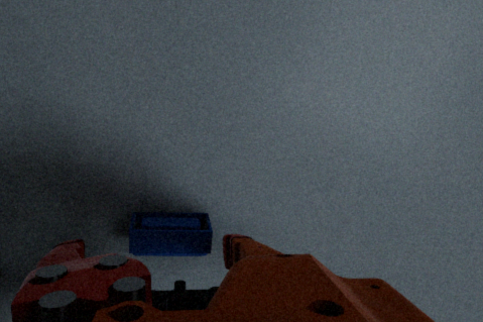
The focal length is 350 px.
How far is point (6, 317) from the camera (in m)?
0.156
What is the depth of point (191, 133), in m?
0.140
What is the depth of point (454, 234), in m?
0.161
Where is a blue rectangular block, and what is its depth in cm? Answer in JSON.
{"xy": [164, 234], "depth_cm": 13.3}
